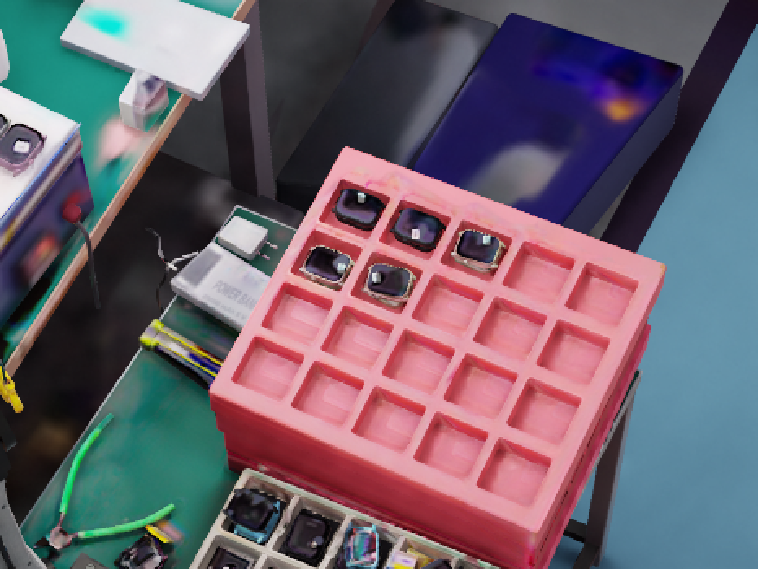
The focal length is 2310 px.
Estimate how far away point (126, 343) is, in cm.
285.4
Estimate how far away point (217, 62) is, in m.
2.403
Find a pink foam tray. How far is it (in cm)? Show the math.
Position in the image: (405, 405)
Edge pixels: (276, 267), (603, 409)
Size in the image = √((603 - 276)² + (409 - 267)²) = 357 px
True size ≈ 36.5 cm
Depth = focal length · true size / size in the image = 2310 · 36.5 / 357 = 236.2 cm
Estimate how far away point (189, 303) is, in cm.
256.7
